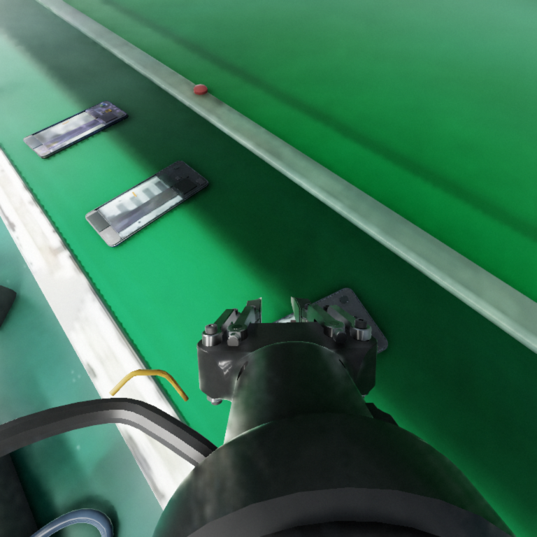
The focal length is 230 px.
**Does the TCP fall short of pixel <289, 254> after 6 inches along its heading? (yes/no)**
no

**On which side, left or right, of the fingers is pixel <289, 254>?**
right

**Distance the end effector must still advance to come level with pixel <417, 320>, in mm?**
Around 13 millimeters to go.

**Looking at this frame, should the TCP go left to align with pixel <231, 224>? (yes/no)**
yes

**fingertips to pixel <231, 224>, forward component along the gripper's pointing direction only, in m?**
0.09 meters along the approach axis.

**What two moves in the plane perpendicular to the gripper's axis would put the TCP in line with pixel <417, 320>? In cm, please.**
Move 16 centimeters right and 3 centimeters down.

